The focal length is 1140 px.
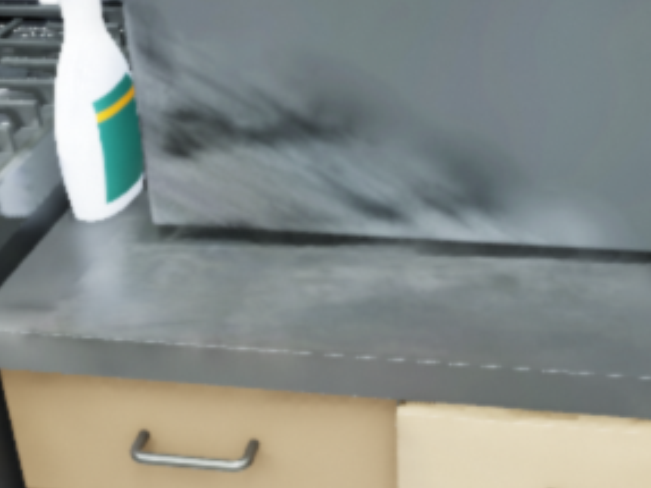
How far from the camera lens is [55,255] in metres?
1.04

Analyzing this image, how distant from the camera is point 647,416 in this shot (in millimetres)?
845

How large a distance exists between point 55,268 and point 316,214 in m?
0.23

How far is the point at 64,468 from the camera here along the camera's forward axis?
1.02 metres

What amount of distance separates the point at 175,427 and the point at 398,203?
270 mm

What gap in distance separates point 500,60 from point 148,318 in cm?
35.2

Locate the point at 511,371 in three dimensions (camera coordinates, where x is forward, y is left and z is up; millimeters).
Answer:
(850, -140, -95)

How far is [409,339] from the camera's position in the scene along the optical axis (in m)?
0.89

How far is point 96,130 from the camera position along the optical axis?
1.06m

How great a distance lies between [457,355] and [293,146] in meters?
0.24

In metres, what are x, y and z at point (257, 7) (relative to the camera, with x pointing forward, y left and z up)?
(0.928, 0.055, 0.190)

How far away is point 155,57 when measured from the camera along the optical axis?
0.97 metres

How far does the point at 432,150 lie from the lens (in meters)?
0.96

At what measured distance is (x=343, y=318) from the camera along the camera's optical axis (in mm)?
921
